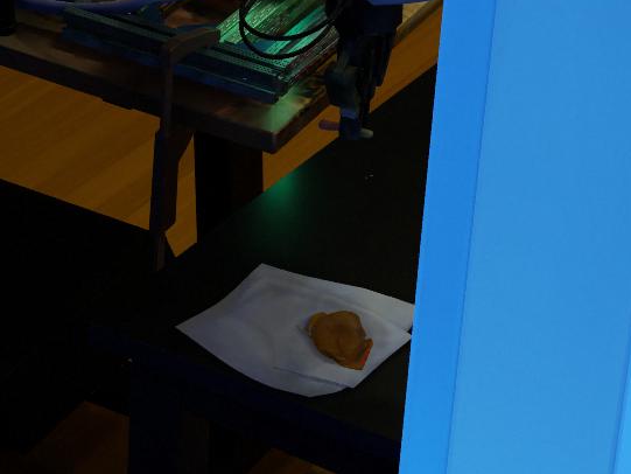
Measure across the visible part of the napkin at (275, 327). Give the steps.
Actual size ≈ 19.4 cm
Edge pixels: (204, 310), (390, 355)
Size in pixels = √((390 − 204)² + (355 − 310)²) = 191 px
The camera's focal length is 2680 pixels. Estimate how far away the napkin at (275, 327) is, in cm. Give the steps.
Depth = focal length × actual size ÷ size in pixels = 2680 × 19.4 ÷ 191 = 272.2 cm
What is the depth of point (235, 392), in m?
2.58
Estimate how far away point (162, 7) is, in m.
3.13
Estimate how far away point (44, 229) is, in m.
3.76
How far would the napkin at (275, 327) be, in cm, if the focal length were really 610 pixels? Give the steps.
Depth = focal length × actual size ÷ size in pixels = 610 × 19.4 ÷ 191 = 62.0 cm
